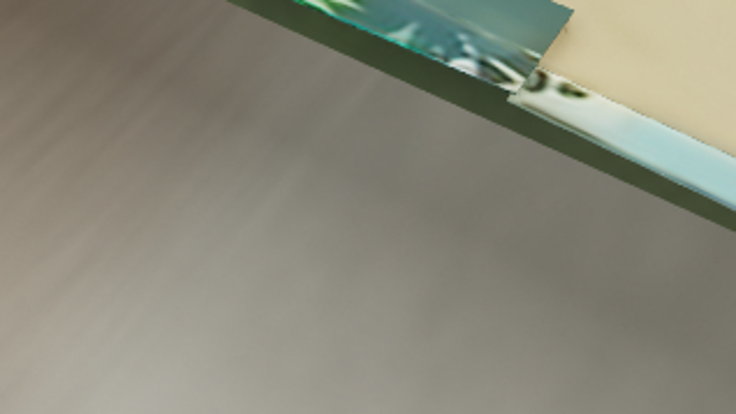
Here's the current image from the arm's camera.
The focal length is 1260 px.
pixel (x=392, y=3) observed depth ... 335 mm
depth of pixel (x=535, y=135) ... 367 mm
distance from camera to pixel (x=350, y=45) ... 387 mm
pixel (x=697, y=47) distance from viewpoint ... 335 mm
